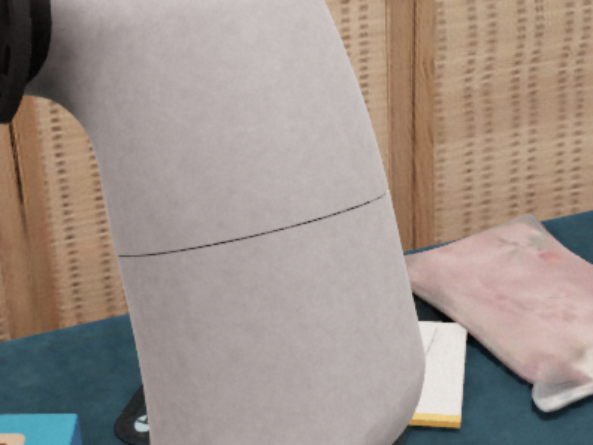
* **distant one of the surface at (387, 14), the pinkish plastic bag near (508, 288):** The surface at (387, 14).
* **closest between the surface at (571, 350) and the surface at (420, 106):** The surface at (571, 350).
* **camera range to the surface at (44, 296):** 1.82 m.
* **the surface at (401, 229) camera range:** 1.95 m.
